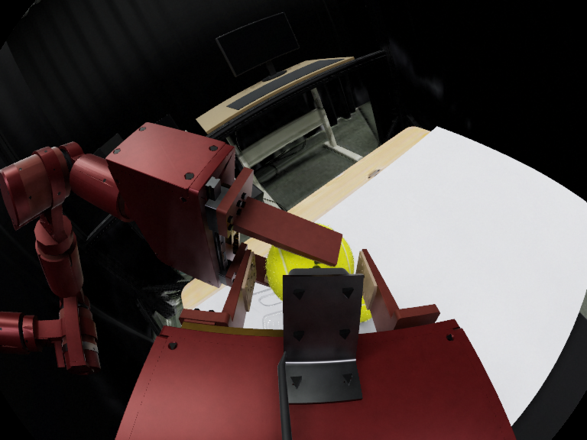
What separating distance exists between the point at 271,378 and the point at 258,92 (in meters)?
1.41

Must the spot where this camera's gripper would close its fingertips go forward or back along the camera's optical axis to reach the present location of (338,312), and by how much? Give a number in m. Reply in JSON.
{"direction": "back", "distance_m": 0.095}

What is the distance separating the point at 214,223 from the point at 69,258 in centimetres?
26.2

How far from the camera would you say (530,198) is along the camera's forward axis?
0.937ft

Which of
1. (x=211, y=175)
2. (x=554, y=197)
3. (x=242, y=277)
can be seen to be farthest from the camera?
(x=554, y=197)

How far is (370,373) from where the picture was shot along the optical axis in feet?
0.23

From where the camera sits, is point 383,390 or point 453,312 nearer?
point 383,390

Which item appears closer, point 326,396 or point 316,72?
point 326,396

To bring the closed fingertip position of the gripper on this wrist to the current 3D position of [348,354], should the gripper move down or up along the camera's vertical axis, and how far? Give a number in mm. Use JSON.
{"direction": "down", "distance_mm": 18}

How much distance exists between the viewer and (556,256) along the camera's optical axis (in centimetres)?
20.3

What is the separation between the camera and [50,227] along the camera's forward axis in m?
0.16

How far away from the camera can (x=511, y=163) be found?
350 millimetres

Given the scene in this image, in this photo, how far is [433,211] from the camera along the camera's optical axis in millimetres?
373

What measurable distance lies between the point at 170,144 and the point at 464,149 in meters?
0.59

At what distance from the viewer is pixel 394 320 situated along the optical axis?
0.10 metres

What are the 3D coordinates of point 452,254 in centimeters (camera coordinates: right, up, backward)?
(25.1, -5.5, -30.6)

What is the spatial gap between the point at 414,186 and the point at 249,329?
1.453 ft

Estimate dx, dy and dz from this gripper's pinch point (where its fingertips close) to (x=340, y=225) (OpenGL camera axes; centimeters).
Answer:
(7.9, 2.1, -26.7)

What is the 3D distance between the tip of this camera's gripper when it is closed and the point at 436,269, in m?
0.25

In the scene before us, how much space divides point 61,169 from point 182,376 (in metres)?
0.23

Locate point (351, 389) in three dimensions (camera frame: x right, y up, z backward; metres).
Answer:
(0.020, -0.058, -0.064)

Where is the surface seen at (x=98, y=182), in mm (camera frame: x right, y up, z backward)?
(-171, 32, -152)

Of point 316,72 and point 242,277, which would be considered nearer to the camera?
point 242,277

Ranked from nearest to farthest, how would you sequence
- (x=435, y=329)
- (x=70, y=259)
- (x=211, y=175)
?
(x=435, y=329) < (x=211, y=175) < (x=70, y=259)

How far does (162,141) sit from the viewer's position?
0.400ft

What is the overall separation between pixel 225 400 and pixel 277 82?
4.926ft

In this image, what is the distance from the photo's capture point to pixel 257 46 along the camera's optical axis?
1.28 m
